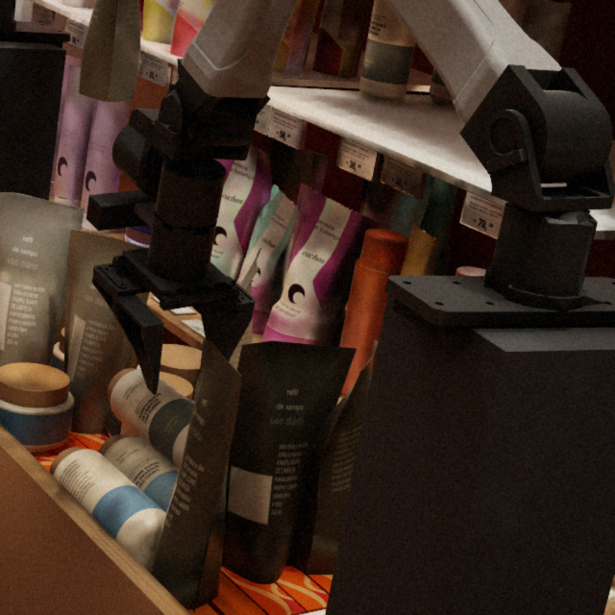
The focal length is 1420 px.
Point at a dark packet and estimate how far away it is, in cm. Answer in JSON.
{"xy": [199, 561], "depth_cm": 118.5}
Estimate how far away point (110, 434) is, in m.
1.489
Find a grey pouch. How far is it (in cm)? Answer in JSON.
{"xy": [110, 51], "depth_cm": 145.7}
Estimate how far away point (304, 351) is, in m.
1.237
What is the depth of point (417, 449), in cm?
96.7
